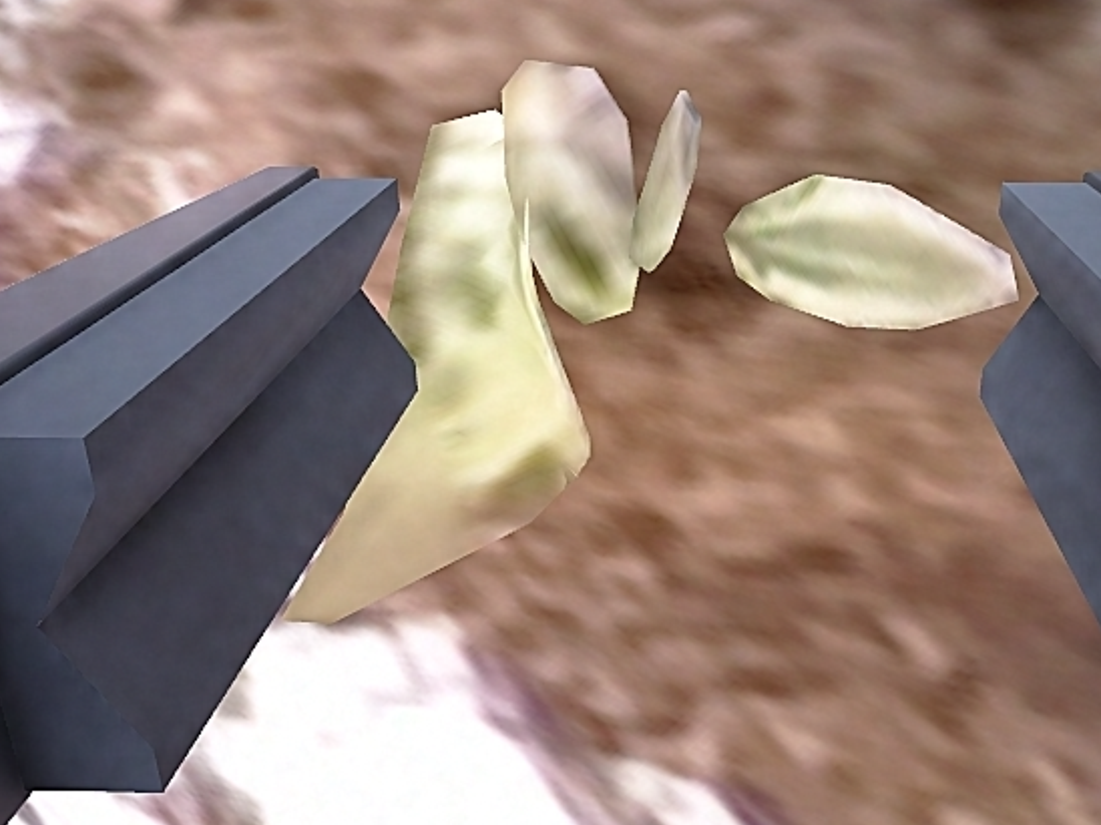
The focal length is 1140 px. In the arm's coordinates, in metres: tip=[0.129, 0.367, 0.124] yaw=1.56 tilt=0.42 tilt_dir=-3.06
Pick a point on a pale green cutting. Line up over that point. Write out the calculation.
Pale green cutting: pixel (585, 219)
Spot straight below the gripper: (728, 335)
Error right in the picture ~ -0.024 m
Error up in the picture ~ 0.019 m
Picture right, in the arm's axes = (cos(yaw), sin(yaw)) = (cos(1.56), sin(1.56)) = (0.011, 1.000)
Picture up, in the arm's axes = (-sin(yaw), cos(yaw)) = (-1.000, 0.011)
Move = error right * picture right + error up * picture up = -0.024 * (0.011, 1.000) + 0.019 * (-1.000, 0.011) = (-0.019, -0.024) m
Goal = tip + move = (0.129, 0.367) + (-0.019, -0.024) = (0.110, 0.343) m
Length of the move = sqrt((-0.019)**2 + (-0.024)**2) = 0.031 m
Lined up before moving (within 0.02 m)? 0.031 >= 0.02, so no
